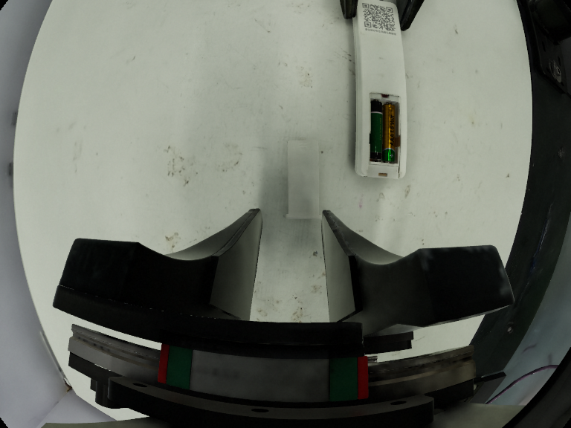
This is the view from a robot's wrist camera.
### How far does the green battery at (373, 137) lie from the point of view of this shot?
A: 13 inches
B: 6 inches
B: 6 inches

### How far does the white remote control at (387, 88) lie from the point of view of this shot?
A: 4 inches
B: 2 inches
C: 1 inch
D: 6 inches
D: 6 inches

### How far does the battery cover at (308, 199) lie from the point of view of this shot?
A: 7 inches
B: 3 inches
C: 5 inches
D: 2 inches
A: 7 inches

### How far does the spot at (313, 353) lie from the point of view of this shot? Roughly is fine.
1 inch

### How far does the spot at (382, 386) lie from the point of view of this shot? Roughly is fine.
1 inch

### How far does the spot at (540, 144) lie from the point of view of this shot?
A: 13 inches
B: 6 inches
B: 6 inches

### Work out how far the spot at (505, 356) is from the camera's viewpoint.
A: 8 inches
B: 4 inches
A: 8 inches

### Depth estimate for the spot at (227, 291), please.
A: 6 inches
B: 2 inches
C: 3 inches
C: 3 inches

